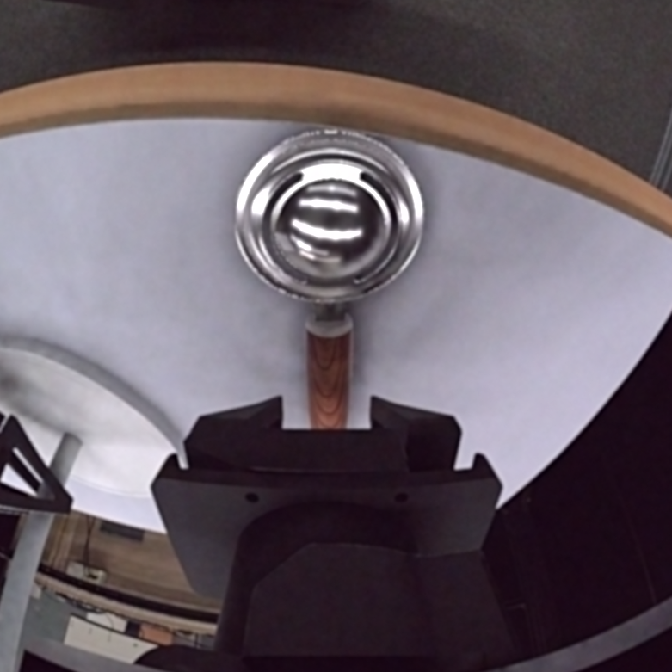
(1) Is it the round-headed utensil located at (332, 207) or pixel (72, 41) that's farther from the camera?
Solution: pixel (72, 41)
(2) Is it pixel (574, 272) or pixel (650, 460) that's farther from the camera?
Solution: pixel (650, 460)
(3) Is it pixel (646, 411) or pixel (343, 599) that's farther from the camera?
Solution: pixel (646, 411)
